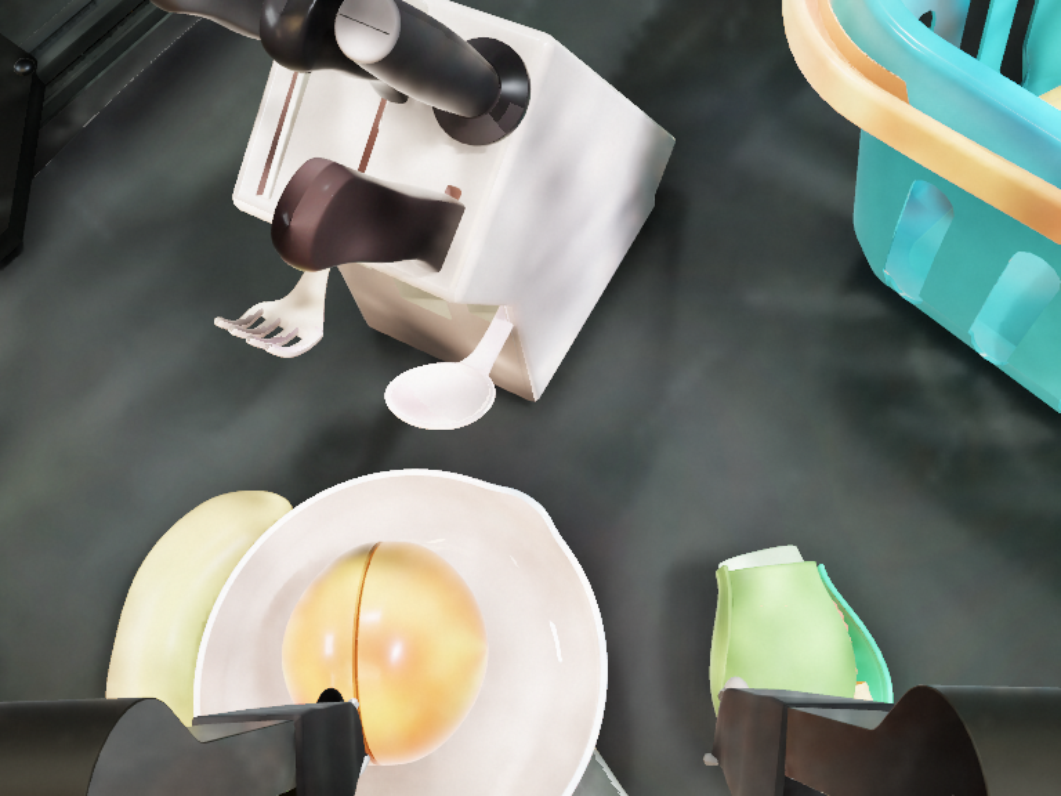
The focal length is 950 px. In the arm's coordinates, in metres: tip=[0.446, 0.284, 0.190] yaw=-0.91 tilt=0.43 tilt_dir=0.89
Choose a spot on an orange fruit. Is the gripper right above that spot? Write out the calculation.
Orange fruit: pixel (408, 601)
Spot straight below the gripper: (574, 774)
Offset right in the image ≈ -0.040 m
Offset up in the image ≈ 0.038 m
Image right, in the arm's axes = (cos(yaw), sin(yaw)) = (cos(-0.91), sin(-0.91)) = (0.614, -0.790)
Image up, in the arm's axes = (-sin(yaw), cos(yaw)) = (0.790, 0.614)
Move = offset right × image right + offset up × image up = -0.040 × (0.614, -0.790) + 0.038 × (0.790, 0.614) = (0.005, 0.055) m
New position = tip + move = (0.446, 0.284) + (0.005, 0.055) = (0.451, 0.339) m
Length of the move = √(0.005² + 0.055²) = 0.055 m
Lined up (within 0.02 m)? 0.055 ≥ 0.02, so no
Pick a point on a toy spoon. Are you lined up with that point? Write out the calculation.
Toy spoon: pixel (420, 393)
Spot straight below the gripper: (574, 774)
Offset right in the image ≈ -0.036 m
Offset up in the image ≈ 0.089 m
Image right, in the arm's axes = (cos(yaw), sin(yaw)) = (cos(-0.91), sin(-0.91)) = (0.614, -0.790)
Image up, in the arm's axes = (-sin(yaw), cos(yaw)) = (0.790, 0.614)
Move = offset right × image right + offset up × image up = -0.036 × (0.614, -0.790) + 0.089 × (0.790, 0.614) = (0.048, 0.083) m
New position = tip + move = (0.446, 0.284) + (0.048, 0.083) = (0.494, 0.367) m
Length of the move = √(0.048² + 0.083²) = 0.096 m
Lined up (within 0.02 m)? 0.096 ≥ 0.02, so no
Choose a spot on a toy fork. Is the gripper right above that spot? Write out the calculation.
Toy fork: pixel (299, 317)
Spot straight below the gripper: (574, 774)
Offset right in the image ≈ -0.072 m
Offset up in the image ≈ 0.116 m
Image right, in the arm's axes = (cos(yaw), sin(yaw)) = (cos(-0.91), sin(-0.91)) = (0.614, -0.790)
Image up, in the arm's axes = (-sin(yaw), cos(yaw)) = (0.790, 0.614)
Move = offset right × image right + offset up × image up = -0.072 × (0.614, -0.790) + 0.116 × (0.790, 0.614) = (0.047, 0.128) m
New position = tip + move = (0.446, 0.284) + (0.047, 0.128) = (0.493, 0.412) m
Length of the move = √(0.047² + 0.128²) = 0.136 m
Lined up (within 0.02 m)? 0.136 ≥ 0.02, so no
